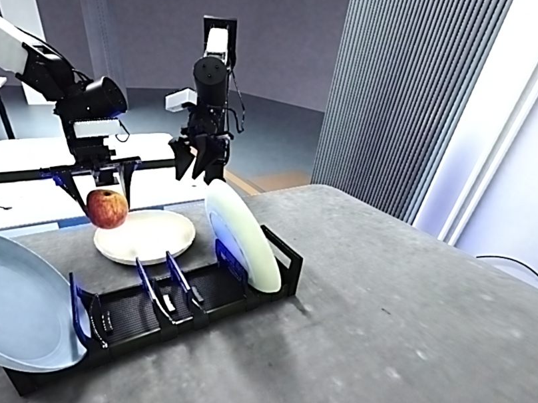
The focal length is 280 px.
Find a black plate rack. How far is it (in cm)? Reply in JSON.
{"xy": [202, 298], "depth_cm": 44.9}
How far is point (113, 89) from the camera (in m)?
0.494
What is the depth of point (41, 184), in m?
0.806
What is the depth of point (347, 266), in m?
0.576
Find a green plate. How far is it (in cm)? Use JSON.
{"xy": [248, 253], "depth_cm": 36.9}
